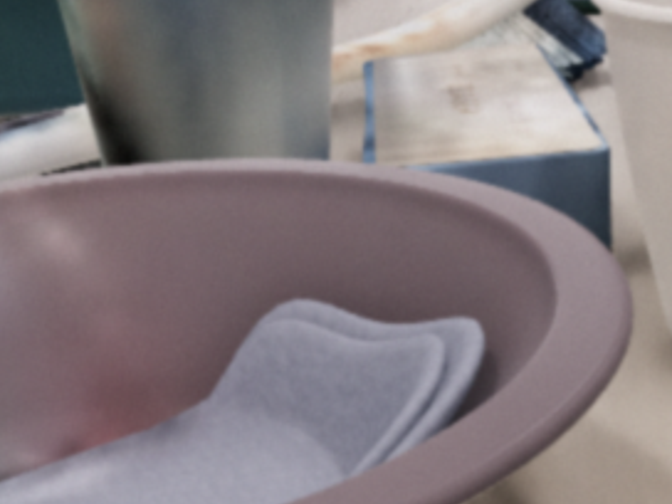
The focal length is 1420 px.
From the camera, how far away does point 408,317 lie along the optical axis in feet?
0.766

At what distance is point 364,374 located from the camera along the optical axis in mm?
224

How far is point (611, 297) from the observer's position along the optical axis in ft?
0.612

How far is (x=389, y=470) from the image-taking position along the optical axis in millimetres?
146

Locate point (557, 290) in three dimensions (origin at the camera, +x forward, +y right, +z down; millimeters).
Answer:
(192, 30, 5)

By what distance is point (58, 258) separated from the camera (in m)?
0.265

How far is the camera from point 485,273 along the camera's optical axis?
0.220 m

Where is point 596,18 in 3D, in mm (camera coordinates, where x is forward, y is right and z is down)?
(647, 116, -104)

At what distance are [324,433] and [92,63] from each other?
0.122m

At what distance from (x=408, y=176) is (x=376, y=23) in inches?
17.85

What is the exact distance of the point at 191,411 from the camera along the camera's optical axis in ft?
0.816

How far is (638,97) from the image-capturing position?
10.38 inches

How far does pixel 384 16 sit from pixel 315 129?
0.397m

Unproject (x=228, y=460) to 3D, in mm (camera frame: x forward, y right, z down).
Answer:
(230, -18, 34)

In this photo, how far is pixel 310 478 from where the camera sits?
220mm
